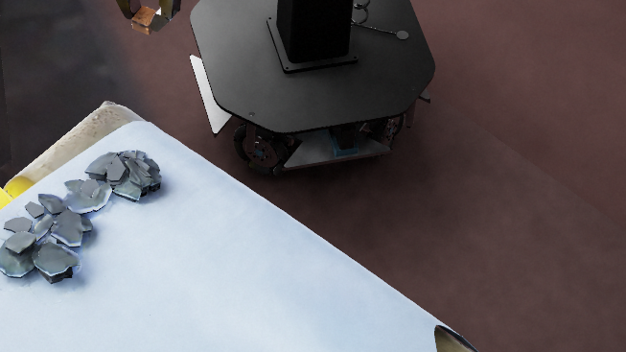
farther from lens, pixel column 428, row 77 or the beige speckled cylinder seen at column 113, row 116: pixel column 428, row 77
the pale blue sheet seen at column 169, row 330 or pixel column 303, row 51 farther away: pixel column 303, row 51
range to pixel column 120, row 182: 4.15 m
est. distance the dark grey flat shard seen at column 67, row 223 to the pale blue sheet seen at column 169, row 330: 0.29 m
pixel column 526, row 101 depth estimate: 5.50 m
